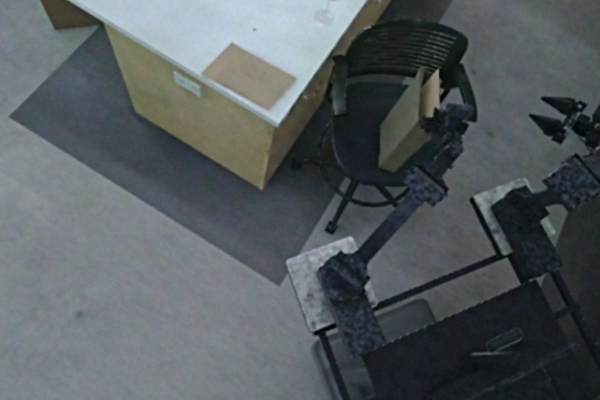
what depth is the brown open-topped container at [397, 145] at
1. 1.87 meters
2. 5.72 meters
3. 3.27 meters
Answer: 1
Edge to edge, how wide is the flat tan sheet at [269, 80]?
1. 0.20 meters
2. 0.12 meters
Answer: 1
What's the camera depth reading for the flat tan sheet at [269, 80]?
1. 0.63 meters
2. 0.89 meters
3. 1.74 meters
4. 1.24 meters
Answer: 3
